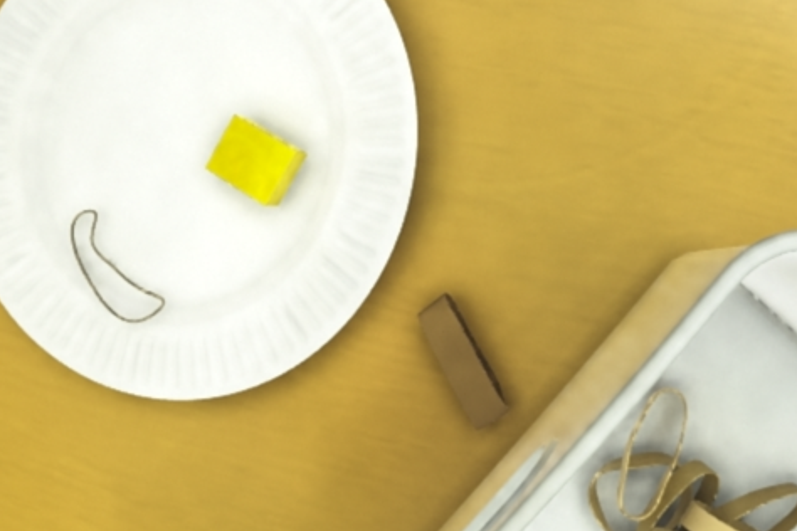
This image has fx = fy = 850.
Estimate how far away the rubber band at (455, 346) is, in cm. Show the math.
Physical size: about 5.5 cm
Edge pixels: (432, 303), (494, 420)
Size in the image = sqrt((494 - 432)^2 + (420 - 303)^2) = 132 px
Depth = focal length * physical size / size in the image = 850 * 5.5 / 132 = 35.4 cm
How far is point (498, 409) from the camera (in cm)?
34.7
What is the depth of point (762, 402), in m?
0.343
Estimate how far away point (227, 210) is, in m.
0.355
